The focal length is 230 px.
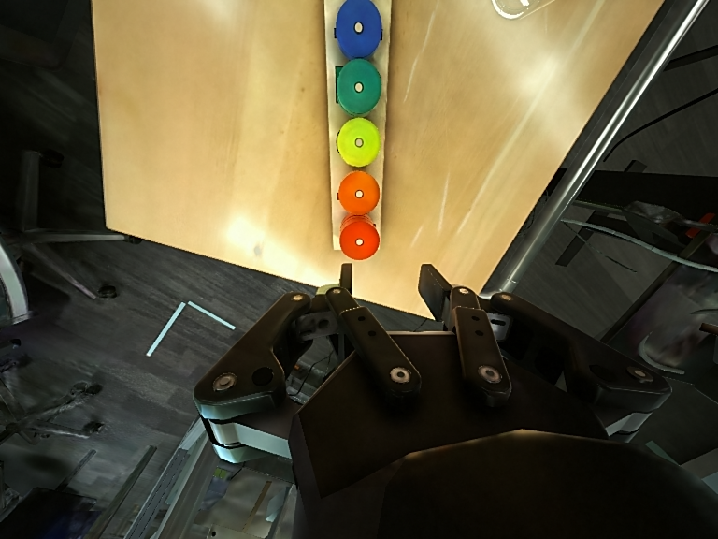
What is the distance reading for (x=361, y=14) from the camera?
7.08 inches

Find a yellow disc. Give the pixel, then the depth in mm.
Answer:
(370,147), 199 mm

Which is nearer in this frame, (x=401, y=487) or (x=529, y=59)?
(x=401, y=487)

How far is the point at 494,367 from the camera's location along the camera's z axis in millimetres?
66

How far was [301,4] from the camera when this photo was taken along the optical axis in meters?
0.19

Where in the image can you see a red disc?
(371, 242)

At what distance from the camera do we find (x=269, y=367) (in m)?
0.07

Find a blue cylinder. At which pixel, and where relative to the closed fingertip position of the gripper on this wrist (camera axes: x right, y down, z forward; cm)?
[362, 15], offset (-1.6, -20.1, 1.6)

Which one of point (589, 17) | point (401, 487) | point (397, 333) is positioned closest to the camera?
point (401, 487)

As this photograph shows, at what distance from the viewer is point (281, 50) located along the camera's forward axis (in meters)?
0.20

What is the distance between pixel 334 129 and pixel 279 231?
122 mm

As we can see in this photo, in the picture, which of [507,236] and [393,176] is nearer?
[393,176]

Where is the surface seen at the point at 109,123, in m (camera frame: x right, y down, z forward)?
(-0.233, -0.137, 0.216)

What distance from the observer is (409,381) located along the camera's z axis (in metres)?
0.06

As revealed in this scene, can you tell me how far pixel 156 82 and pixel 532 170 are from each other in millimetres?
380

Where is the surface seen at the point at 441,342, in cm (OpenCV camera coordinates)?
(3.0, 2.7, 8.5)

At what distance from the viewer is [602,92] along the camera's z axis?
9.01 inches

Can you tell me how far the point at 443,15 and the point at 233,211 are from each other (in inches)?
10.53

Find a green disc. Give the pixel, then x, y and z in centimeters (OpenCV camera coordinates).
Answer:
[369,95], at (0.9, -14.4, 19.3)

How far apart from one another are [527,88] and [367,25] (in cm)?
16.3

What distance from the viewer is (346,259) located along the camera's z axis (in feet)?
0.94

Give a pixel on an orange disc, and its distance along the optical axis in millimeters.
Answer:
(368, 182), 200 millimeters
